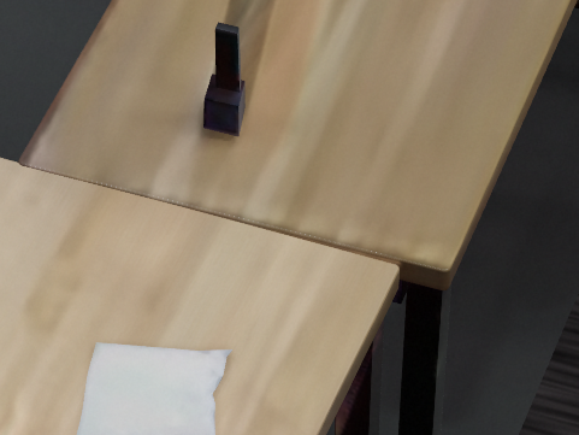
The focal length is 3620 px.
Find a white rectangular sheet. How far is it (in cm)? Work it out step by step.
Position in the image: (160, 401)
Endpoints: (84, 392), (213, 399)
Span in the image = √((213 − 84)² + (399 − 392)²) = 129 px
Actual span ≈ 16.2 cm
Depth = focal length × actual span / span in the image = 3620 × 16.2 / 129 = 454.6 cm
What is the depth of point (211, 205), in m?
4.736
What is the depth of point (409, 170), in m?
4.776
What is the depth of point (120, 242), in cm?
469.6
